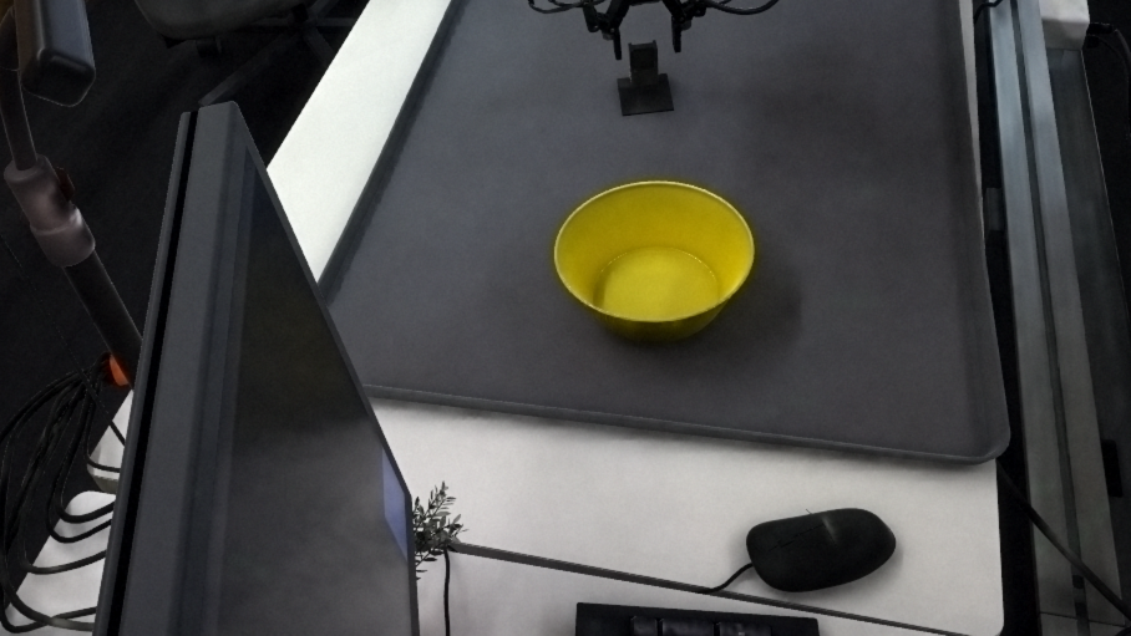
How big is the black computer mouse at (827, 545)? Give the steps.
Actual size ≈ 10.8 cm
Edge pixels: (752, 565), (891, 530)
Apparent size = √((891 − 752)² + (565 − 530)²) = 143 px
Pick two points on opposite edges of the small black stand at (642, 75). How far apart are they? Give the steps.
Actual size ≈ 7.7 cm
Edge pixels: (637, 45), (648, 112)
Apparent size = √((648 − 637)² + (112 − 45)²) = 68 px
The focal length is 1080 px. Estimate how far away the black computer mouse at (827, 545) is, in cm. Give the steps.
Distance = focal length × actual size / apparent size = 1080 × 10.8 / 143 = 81.6 cm
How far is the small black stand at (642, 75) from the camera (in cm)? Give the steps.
Distance = focal length × actual size / apparent size = 1080 × 7.7 / 68 = 122.3 cm
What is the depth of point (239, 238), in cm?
45.8
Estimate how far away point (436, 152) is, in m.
1.209
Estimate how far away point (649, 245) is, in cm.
105.4
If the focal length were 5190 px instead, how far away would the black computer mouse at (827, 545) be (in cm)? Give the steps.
Distance = focal length × actual size / apparent size = 5190 × 10.8 / 143 = 392.0 cm
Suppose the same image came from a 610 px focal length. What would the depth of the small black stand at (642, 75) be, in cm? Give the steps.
Distance = focal length × actual size / apparent size = 610 × 7.7 / 68 = 69.1 cm
